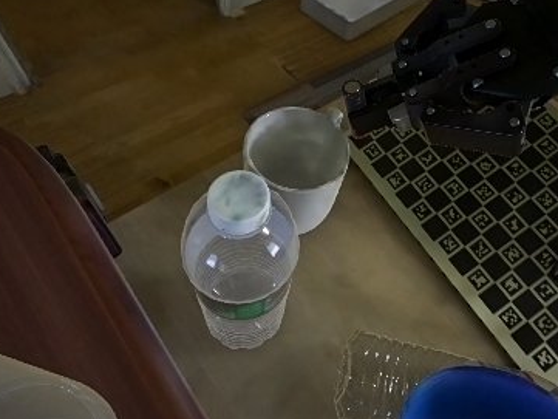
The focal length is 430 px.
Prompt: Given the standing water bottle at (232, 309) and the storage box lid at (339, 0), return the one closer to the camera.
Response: standing water bottle

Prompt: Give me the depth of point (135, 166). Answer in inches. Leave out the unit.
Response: 59.2

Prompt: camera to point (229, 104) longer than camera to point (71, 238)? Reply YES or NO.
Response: YES

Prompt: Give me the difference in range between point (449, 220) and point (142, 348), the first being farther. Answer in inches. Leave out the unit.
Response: 7.5

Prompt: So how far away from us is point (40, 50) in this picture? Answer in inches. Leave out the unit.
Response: 68.0

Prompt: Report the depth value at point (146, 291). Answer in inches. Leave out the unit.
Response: 14.7

